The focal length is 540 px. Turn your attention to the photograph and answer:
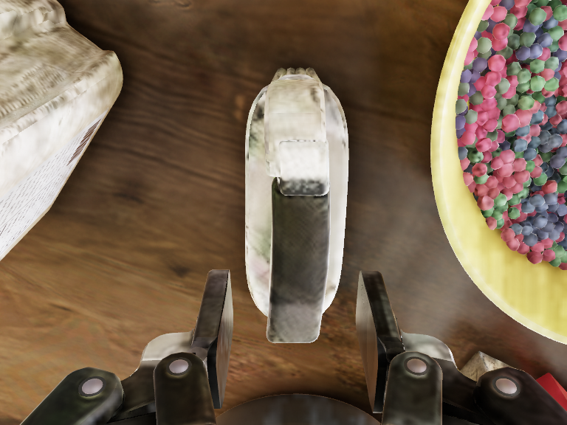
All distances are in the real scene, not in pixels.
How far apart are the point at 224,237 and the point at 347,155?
7.5cm

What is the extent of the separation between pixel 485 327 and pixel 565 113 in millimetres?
122

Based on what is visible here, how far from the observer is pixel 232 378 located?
287 mm

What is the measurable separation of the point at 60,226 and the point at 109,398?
5.97 inches

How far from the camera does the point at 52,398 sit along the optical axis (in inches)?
4.57

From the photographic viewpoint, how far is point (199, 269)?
0.849 feet

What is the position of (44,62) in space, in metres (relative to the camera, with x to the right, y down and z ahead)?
(-0.076, -0.048, 0.173)

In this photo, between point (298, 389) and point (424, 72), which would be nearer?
point (424, 72)

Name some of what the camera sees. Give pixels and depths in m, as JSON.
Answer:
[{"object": "yellow bowl", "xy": [537, 282], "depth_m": 0.205}, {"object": "small multicoloured balls", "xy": [517, 91], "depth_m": 0.191}]

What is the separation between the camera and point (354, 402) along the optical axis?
0.293 meters

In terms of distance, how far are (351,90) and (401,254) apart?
0.081 m

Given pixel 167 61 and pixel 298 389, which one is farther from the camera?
pixel 298 389

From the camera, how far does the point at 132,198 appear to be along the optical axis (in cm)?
24.3

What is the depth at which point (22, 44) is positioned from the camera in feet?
0.566

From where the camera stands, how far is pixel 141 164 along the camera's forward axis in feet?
0.776

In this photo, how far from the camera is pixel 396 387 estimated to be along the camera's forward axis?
0.118m

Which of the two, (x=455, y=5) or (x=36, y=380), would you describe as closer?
(x=455, y=5)

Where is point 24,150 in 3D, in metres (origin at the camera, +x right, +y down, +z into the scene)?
(-0.064, -0.015, 0.135)
